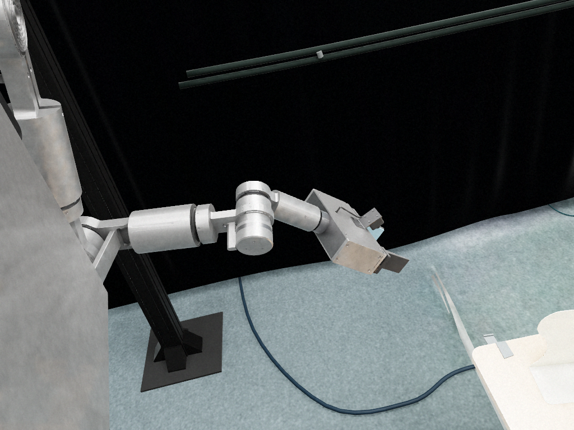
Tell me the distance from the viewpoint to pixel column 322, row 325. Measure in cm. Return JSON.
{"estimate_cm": 194}
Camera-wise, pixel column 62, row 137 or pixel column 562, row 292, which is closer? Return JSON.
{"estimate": "pixel column 62, row 137"}
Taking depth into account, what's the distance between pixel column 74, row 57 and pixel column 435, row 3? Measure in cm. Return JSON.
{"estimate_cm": 118}
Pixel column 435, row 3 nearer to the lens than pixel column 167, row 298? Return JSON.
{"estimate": true}
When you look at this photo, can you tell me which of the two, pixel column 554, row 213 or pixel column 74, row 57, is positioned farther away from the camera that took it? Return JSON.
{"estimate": "pixel column 554, row 213"}
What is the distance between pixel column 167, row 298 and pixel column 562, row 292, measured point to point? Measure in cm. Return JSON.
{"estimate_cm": 152}
